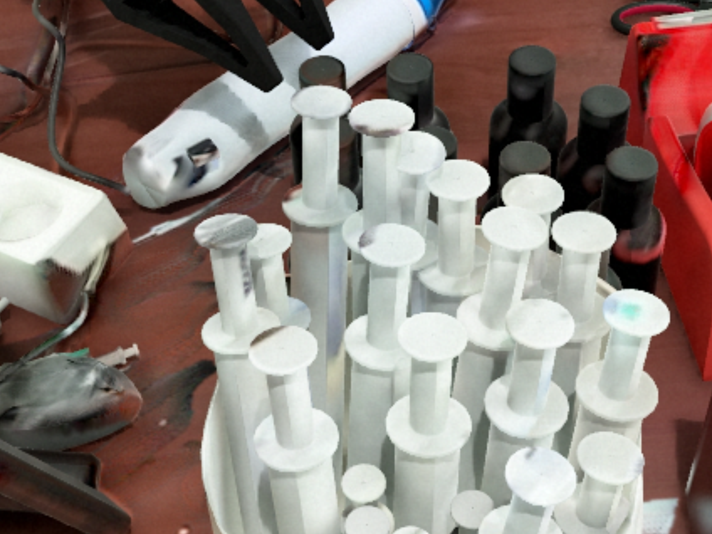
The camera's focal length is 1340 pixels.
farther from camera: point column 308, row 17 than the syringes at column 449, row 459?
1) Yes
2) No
1)

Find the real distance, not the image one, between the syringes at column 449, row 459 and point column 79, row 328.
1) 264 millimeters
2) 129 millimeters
1)

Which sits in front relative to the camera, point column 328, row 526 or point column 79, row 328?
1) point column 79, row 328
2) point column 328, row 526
2)

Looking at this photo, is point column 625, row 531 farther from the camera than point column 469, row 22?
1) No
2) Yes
1)

